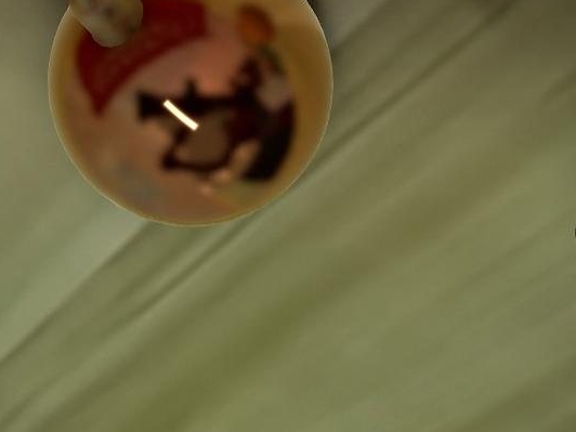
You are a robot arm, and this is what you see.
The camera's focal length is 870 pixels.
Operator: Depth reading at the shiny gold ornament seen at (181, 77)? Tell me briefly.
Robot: About 123mm.
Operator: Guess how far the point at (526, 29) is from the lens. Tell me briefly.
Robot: Around 159mm.
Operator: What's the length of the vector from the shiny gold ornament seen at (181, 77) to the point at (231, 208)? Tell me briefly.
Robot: ~24mm
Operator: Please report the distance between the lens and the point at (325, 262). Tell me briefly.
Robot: I'd say 199mm.
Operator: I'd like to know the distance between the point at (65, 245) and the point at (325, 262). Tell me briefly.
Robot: 62mm or so.
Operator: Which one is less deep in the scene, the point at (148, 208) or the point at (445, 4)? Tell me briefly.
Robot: Going with the point at (148, 208).
